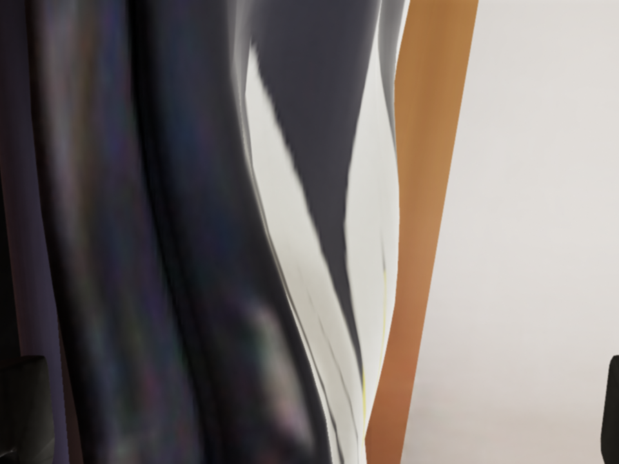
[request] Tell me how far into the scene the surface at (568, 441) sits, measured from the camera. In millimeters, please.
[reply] 1433 mm.
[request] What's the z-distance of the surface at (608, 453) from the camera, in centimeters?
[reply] 12.2 cm.
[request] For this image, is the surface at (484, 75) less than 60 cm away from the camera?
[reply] No.
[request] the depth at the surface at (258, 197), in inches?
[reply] 4.0 in.
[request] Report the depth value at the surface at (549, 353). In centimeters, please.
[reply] 134.7 cm.
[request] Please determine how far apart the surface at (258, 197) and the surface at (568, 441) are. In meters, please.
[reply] 1.430 m.
